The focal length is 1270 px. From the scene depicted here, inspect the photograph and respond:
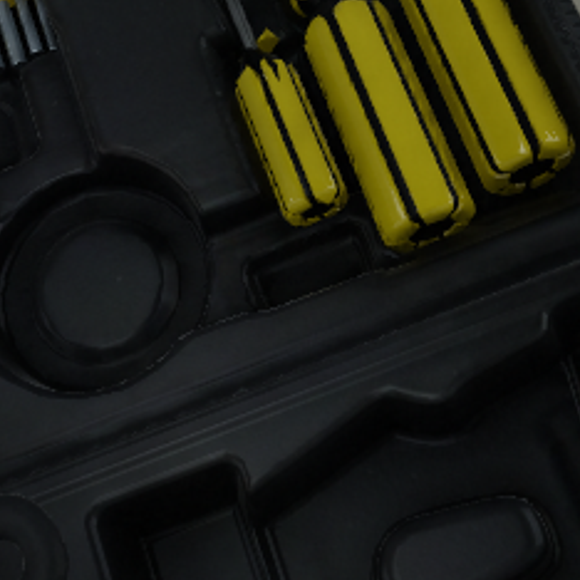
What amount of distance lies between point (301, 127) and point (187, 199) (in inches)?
1.28

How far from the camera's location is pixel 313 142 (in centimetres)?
30.4

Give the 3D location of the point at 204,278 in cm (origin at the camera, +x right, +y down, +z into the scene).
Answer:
(-2.1, -0.3, 31.4)

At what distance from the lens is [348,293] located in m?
0.29

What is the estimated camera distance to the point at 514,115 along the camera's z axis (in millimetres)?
294

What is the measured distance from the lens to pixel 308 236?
30.8 centimetres

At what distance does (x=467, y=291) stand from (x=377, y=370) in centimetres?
2.7

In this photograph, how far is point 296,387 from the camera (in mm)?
280

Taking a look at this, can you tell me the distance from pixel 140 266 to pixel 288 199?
0.04 metres

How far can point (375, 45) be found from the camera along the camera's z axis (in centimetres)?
30.8

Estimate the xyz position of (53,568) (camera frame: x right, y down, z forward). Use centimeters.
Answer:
(-4.2, 4.9, 22.2)

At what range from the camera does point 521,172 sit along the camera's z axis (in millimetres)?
300

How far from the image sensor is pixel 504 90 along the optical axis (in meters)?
0.30

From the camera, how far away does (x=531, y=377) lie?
28.9cm

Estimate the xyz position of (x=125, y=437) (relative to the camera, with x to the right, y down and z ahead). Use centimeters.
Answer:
(-3.7, 3.3, 28.5)

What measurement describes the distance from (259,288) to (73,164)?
58mm

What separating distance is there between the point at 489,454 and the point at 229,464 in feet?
0.19
